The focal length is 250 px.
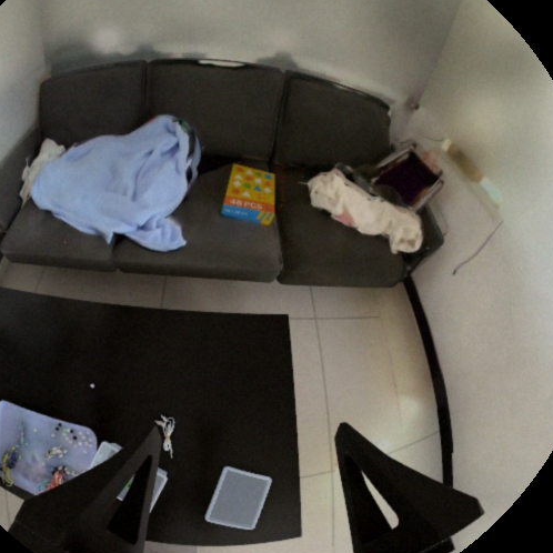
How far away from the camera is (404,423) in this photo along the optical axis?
1086mm

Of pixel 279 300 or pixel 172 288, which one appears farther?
pixel 279 300

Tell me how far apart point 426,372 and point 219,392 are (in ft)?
4.42

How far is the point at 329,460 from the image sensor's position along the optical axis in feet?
3.00

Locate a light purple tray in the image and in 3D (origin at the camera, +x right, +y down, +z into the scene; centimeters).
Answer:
(40,438), at (-61.5, 46.2, 33.8)

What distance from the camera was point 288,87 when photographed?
3.404ft

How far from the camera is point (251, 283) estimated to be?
1.32 metres

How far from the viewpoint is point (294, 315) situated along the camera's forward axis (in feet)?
4.21

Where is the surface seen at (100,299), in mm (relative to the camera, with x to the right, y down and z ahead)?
(-887, 127, 1024)

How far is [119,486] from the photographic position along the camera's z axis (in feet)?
0.17

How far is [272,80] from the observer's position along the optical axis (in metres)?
1.01

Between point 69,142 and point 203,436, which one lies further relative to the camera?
point 69,142

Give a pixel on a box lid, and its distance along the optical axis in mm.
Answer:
(240,501), 439 mm

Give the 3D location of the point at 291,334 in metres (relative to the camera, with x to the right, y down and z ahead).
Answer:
(0.078, 0.293, 1.220)

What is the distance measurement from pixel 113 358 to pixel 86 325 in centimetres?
13.9

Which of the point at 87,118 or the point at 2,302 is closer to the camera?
the point at 2,302

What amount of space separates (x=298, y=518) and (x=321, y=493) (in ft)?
1.74

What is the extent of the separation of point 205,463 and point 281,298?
93.4 cm

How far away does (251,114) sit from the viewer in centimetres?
110.7
